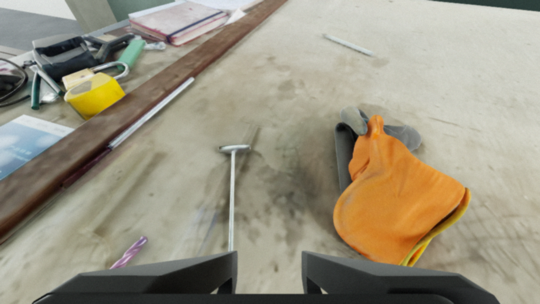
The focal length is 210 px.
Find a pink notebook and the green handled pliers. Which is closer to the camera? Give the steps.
Pink notebook: pixel (198, 18), depth ≈ 52.5 cm
Green handled pliers: pixel (43, 95), depth ≈ 32.0 cm
Compare the depths: 32.0 < 52.5
Closer: green handled pliers
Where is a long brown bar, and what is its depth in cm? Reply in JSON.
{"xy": [97, 134], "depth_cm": 24.8}
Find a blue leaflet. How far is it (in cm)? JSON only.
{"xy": [40, 133], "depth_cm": 25.6}
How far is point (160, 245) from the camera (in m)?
0.179
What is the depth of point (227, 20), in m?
0.568
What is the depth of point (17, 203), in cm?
18.7
